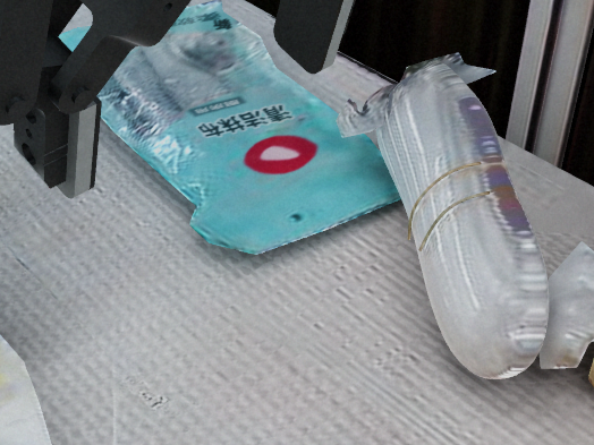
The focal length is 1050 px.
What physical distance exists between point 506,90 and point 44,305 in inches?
15.55

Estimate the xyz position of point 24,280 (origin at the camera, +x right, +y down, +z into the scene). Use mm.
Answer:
(-159, 34, 611)

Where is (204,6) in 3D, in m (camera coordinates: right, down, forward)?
(-0.071, -0.167, 0.805)

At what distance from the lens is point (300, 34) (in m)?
0.33

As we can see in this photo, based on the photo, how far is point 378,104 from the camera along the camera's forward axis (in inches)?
26.22

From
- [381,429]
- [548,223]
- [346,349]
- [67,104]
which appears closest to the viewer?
[67,104]

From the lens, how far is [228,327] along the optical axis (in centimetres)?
58.6

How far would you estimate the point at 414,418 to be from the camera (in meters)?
0.54

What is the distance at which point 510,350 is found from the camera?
1.718 feet

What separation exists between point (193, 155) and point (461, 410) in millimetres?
245

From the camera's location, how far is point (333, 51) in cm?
32.7

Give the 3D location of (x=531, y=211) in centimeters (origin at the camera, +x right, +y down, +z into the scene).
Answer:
(14.9, -0.7, 66.5)

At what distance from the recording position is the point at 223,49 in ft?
2.49

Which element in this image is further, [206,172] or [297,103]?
[297,103]

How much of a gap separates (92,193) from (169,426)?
196mm

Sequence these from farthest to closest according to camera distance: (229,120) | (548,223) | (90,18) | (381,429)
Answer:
(90,18) → (229,120) → (548,223) → (381,429)

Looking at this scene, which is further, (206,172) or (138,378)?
(206,172)

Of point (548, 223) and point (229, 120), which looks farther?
point (229, 120)

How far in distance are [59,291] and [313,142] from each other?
0.20 meters

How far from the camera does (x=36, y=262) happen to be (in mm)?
623

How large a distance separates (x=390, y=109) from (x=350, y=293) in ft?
0.41

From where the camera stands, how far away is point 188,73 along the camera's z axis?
2.402 ft

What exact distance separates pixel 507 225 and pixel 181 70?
0.28 m
